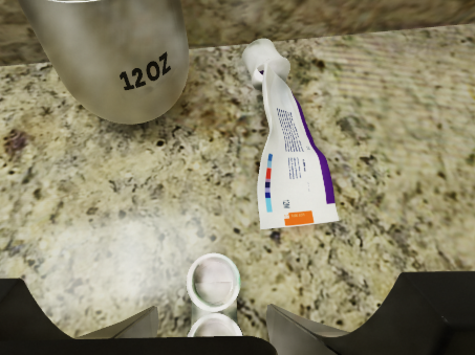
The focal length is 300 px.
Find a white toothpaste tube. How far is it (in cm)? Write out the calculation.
Location: (290, 171)
Opposite edges: (282, 56), (299, 226)
Span in the image = sqrt((299 - 282)^2 + (226 - 56)^2) = 171 px
Real span: about 12.4 cm
Distance = focal length * real span / span in the image = 300 * 12.4 / 171 = 21.8 cm
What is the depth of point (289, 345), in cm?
11.0
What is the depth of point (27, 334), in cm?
5.0
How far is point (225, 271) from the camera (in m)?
0.178
